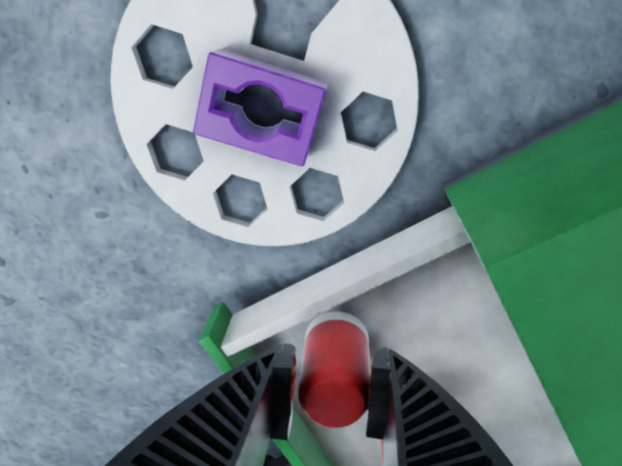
Is the white disc at (349, 35) at less than 2 inches from the camera? Answer: no
how far away is the surface at (4, 117) from the camera in this shot Answer: 5.1 inches
Give me the depth of the surface at (403, 66). Answer: 4.7 inches
Is the surface at (423, 96) more distant from the camera than 8 inches? Answer: no
How far from the camera would you say the surface at (455, 144) is? Answer: 5.0 inches
